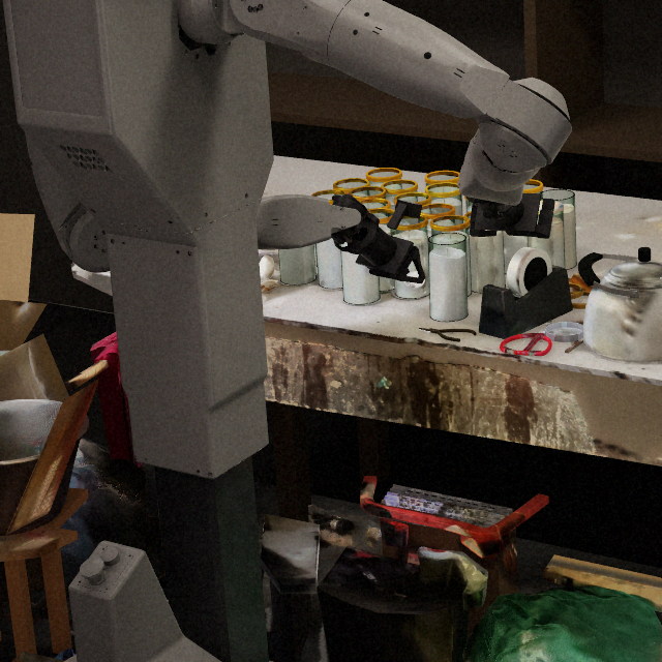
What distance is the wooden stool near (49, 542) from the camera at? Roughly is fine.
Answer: Close to 13 ft.
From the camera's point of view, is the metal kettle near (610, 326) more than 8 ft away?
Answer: yes
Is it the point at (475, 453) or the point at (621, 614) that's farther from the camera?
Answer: The point at (475, 453) is farther.
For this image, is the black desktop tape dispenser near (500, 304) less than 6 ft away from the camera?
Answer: no
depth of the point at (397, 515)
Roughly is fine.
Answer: Depth: 14 ft.
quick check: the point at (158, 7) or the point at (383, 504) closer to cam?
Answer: That's the point at (158, 7).
